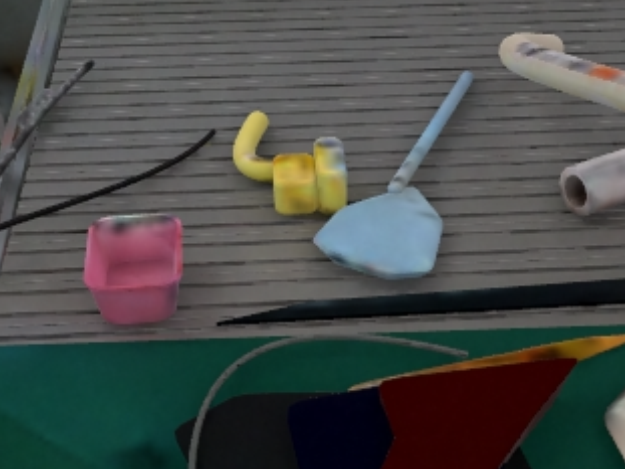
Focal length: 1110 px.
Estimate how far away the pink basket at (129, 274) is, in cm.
90.6
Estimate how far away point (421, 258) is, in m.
0.950
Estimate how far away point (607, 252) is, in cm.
99.2
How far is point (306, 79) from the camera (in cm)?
125.4
